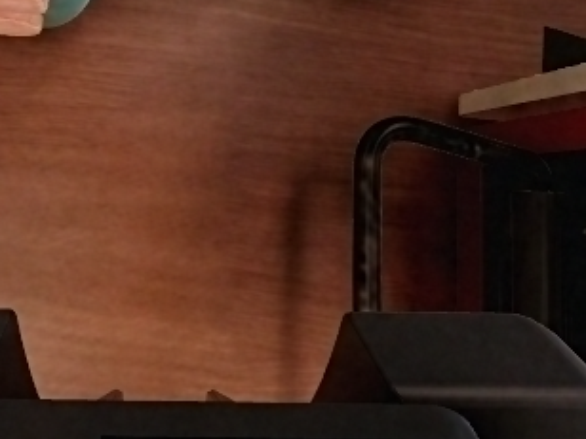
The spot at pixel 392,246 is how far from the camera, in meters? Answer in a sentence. The range from the camera to the spot at pixel 392,246 is 0.215 m.
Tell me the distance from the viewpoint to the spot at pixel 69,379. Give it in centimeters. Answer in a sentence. The distance between the lens and the spot at pixel 69,379 is 17.3 cm.
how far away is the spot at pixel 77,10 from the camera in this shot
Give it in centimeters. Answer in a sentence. The camera sees the spot at pixel 77,10 at a depth of 13.5 cm.
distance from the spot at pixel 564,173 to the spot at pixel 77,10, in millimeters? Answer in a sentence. The Euclidean distance from the spot at pixel 564,173 to the spot at pixel 77,10 measures 155 mm.
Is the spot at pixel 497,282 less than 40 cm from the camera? Yes.
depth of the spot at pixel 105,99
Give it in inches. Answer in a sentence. The distance between the lens and the spot at pixel 105,99 is 6.7 in.
